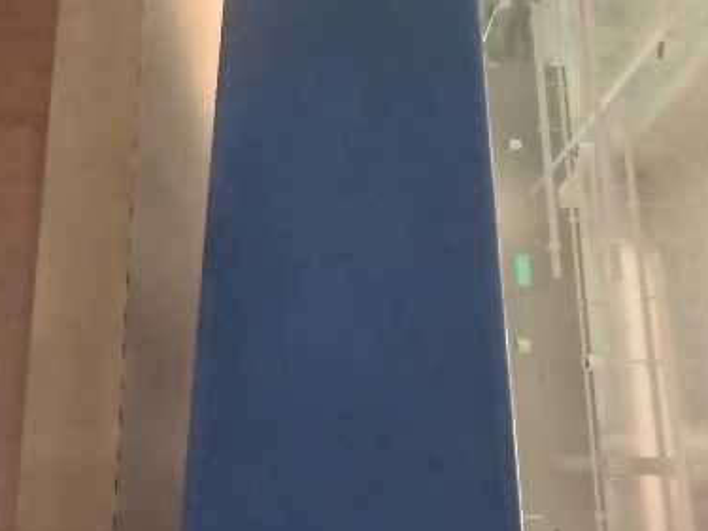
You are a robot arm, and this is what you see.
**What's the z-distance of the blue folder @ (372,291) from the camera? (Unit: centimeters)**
Around 9.2 centimeters

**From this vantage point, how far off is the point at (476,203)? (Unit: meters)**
Around 0.097 meters

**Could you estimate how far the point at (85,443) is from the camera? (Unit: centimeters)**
Around 13.4 centimeters

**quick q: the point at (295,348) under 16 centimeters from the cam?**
Yes

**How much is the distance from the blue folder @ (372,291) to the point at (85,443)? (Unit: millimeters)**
Around 72 millimeters

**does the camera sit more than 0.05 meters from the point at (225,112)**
Yes

